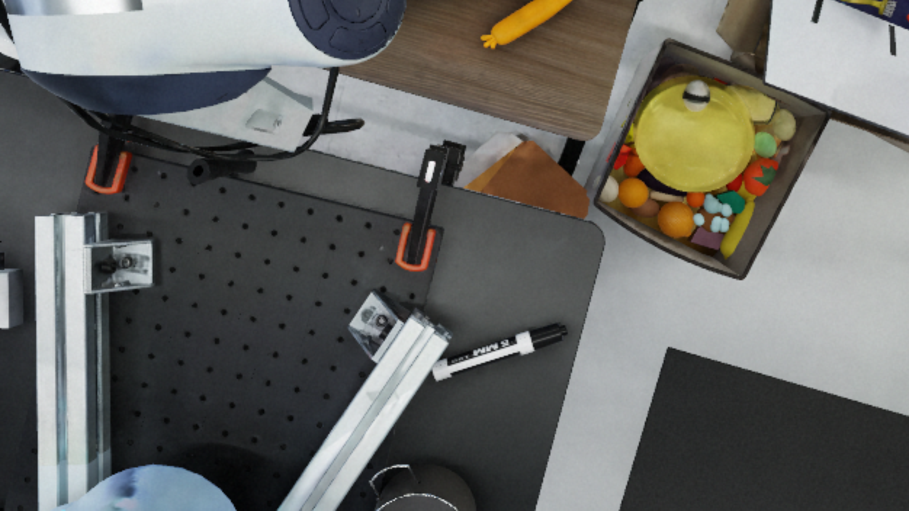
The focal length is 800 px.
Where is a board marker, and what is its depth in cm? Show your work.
Position in the image: (526, 341)
Edges: (433, 373), (566, 329)
Apparent span = √((566 - 433)² + (373 - 329)²) = 140 px
Real span ≈ 12.1 cm
Depth = focal length · real span / apparent span = 800 · 12.1 / 140 = 69.1 cm
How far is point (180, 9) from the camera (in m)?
0.362
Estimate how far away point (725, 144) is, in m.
1.242
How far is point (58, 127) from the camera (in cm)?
68.9
